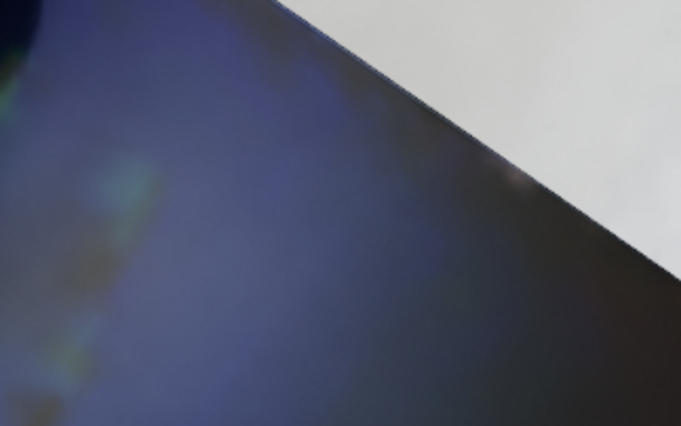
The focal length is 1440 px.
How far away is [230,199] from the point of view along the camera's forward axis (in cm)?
27.8

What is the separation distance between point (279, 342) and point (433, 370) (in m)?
0.030

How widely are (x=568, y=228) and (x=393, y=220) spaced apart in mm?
34

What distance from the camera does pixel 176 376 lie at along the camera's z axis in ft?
0.896

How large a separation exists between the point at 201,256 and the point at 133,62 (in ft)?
0.132

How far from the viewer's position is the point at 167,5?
0.282 meters

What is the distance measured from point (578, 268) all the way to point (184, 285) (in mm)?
76

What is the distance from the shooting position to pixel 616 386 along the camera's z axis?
277mm

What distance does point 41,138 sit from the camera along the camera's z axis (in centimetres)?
27.8

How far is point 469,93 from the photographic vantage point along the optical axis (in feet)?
3.339

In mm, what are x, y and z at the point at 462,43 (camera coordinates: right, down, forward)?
(85, -118, 1022)

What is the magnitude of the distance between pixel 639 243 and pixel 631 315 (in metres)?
0.748

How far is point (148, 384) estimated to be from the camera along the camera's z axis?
27.2 cm

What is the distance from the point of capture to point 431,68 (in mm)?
1019

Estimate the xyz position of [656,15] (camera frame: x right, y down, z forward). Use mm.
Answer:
(219, -136, 1033)

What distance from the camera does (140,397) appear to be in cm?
27.2

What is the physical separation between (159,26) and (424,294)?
73 mm

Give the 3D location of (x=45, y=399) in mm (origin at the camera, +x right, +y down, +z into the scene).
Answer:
(-56, 36, 271)
